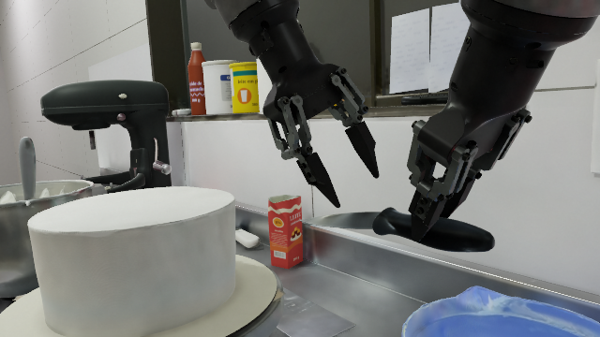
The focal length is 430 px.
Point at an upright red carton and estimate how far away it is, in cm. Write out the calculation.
Pixel: (286, 218)
Edge pixels: (284, 194), (286, 268)
Span in pixels = √((286 - 284)² + (268 - 194)²) = 74 px
True span ≈ 15.1 cm
Depth = focal length · true span / span in pixels = 430 · 15.1 / 74 = 87.7 cm
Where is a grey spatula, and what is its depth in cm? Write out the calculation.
Pixel: (27, 175)
Edge pixels: (27, 136), (27, 200)
Span in pixels = 200 - 136 = 64 px
True span ≈ 10.5 cm
Depth = focal length · true span / span in pixels = 430 · 10.5 / 64 = 70.5 cm
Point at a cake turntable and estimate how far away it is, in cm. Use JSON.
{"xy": [260, 329], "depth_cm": 39.3}
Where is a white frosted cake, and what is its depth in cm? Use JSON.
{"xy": [116, 286], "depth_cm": 36.0}
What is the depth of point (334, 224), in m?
0.439
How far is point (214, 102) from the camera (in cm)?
115.3
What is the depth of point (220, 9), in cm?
38.9
